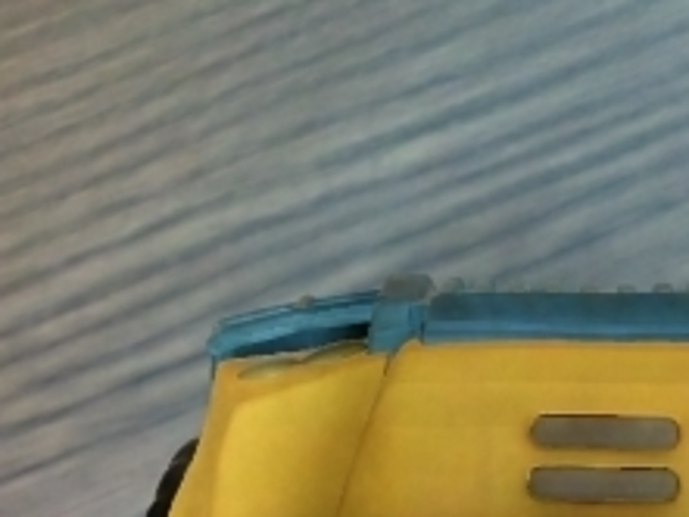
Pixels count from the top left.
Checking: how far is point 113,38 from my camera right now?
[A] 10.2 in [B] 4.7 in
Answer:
[A]
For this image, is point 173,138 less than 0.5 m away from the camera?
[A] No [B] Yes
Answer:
[B]
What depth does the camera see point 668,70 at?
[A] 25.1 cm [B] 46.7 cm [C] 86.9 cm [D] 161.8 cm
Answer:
[A]
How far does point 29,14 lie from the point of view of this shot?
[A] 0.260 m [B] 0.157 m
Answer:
[A]
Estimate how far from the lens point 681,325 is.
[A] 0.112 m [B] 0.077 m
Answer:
[A]
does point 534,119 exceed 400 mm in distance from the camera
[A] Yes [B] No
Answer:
[B]
